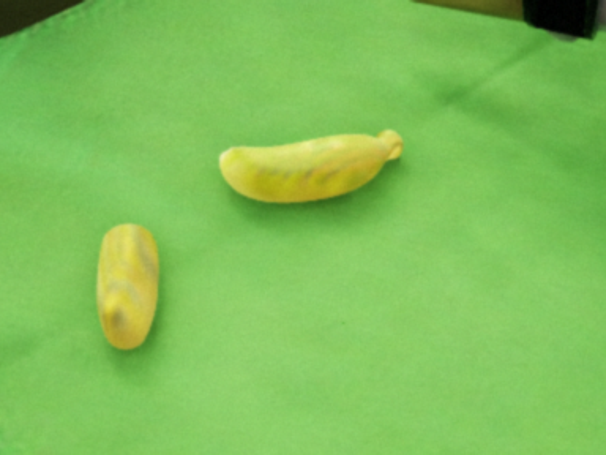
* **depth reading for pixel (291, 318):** 15.5 in
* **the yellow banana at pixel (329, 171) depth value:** 16.3 in
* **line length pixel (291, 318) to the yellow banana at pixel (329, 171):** 2.1 in
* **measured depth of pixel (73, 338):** 15.3 in
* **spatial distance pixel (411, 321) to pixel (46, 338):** 4.5 in
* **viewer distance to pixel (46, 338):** 15.3 in
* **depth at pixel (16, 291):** 15.9 in
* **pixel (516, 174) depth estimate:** 17.1 in
